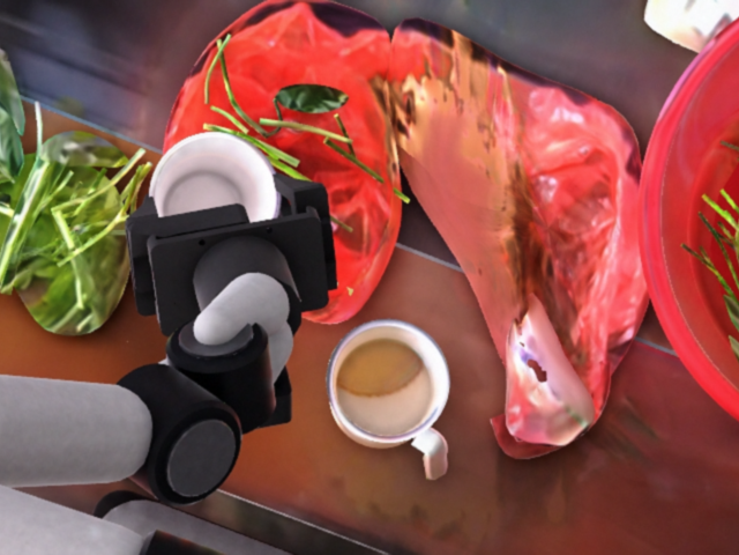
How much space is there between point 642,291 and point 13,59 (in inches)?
17.42

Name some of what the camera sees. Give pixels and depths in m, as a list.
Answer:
- white mug (371,399): 2.187 m
- leftover leaf (311,97): 2.211 m
- cut plant stem (342,139): 2.194 m

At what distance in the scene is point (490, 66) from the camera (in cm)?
226.2

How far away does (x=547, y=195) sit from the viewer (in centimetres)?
225.4

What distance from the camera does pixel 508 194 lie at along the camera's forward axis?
7.350ft

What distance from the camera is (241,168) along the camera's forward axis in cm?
211.3

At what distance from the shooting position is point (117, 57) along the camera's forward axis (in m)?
2.24

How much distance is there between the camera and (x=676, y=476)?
2239 mm

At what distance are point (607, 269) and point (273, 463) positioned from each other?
0.837 feet

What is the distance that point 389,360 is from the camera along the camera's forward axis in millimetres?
2192

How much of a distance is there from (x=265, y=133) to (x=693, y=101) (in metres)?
0.28

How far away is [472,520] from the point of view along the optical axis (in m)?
2.22

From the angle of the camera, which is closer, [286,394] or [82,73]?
[286,394]

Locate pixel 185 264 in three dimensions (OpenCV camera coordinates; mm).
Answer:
(-108, -8, 1987)

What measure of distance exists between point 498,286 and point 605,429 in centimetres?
11.9

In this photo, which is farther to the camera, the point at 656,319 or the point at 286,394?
the point at 656,319

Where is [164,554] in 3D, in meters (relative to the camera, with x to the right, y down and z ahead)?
(-0.096, 0.130, 1.594)
